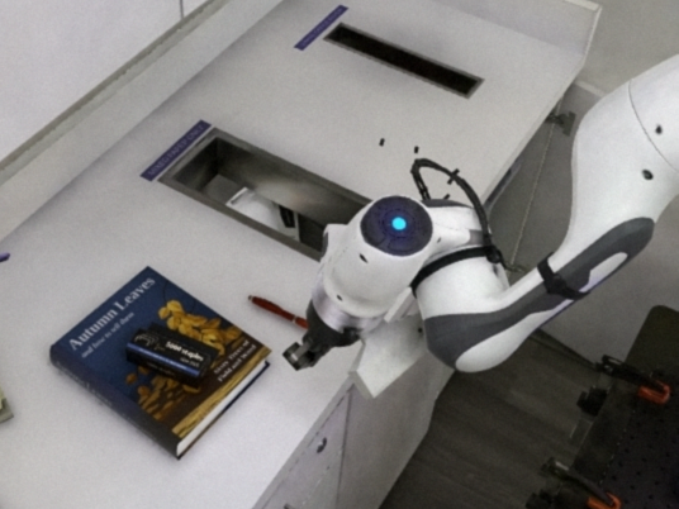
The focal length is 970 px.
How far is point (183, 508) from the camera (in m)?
1.224
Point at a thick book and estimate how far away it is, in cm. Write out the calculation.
Pixel: (101, 367)
Edges: (96, 308), (229, 408)
Span in the image = √((229 - 96)² + (408 - 308)²) = 166 px
Real span ≈ 23.9 cm
Depth = focal length · real span / span in the image = 970 · 23.9 / 166 = 139.7 cm
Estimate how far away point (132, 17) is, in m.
1.040
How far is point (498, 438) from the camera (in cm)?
229.4
